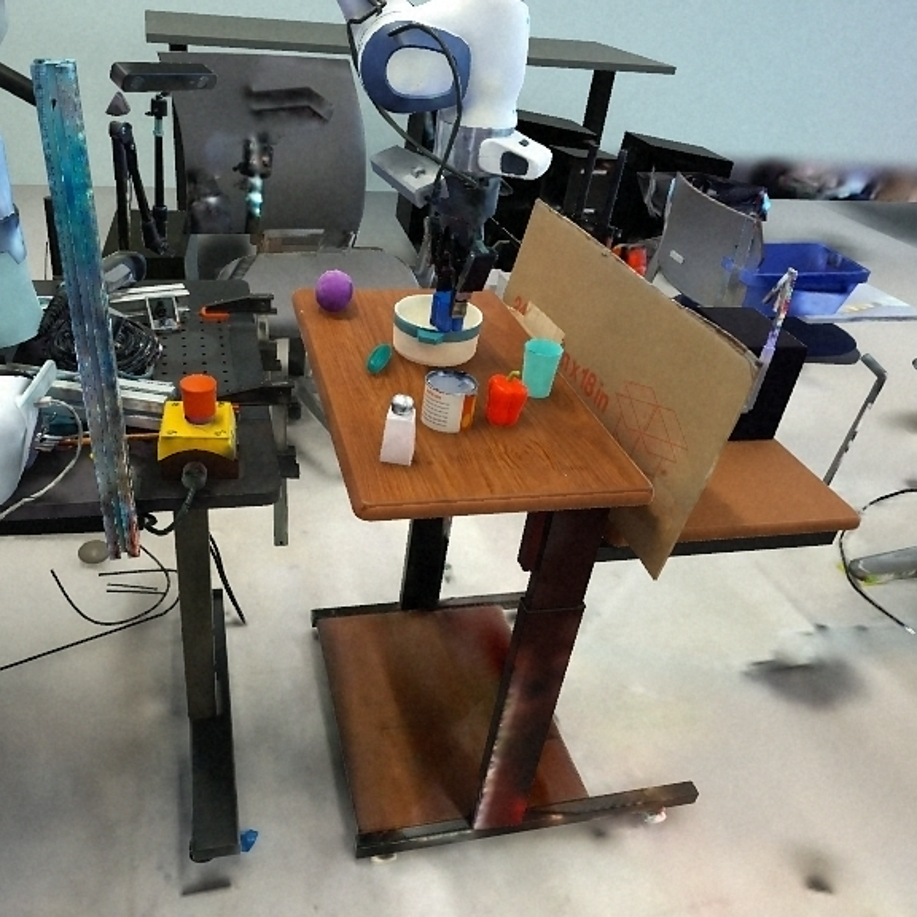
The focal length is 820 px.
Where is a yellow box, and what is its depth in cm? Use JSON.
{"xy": [210, 425], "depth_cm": 86.9}
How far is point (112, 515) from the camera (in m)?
0.808
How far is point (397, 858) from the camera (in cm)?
132.2
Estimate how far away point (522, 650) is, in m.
1.096
